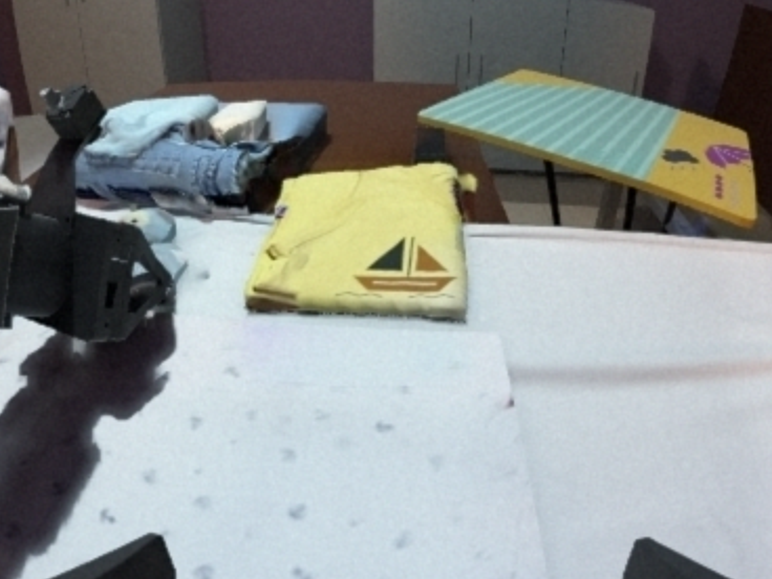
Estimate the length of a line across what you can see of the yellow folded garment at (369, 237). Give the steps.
Physical size ≈ 15.0 cm
Edges: (268, 233), (463, 242)
Size in the image = √((463 − 268)² + (242 − 233)²) = 195 px
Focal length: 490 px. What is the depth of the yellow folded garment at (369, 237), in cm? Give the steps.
Distance = focal length × physical size ÷ size in the image = 490 × 15.0 ÷ 195 = 37.7 cm
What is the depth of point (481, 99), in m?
0.74
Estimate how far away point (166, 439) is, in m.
0.22
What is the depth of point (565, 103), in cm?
75.2
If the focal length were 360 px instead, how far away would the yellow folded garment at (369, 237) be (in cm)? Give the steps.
Distance = focal length × physical size ÷ size in the image = 360 × 15.0 ÷ 195 = 27.7 cm
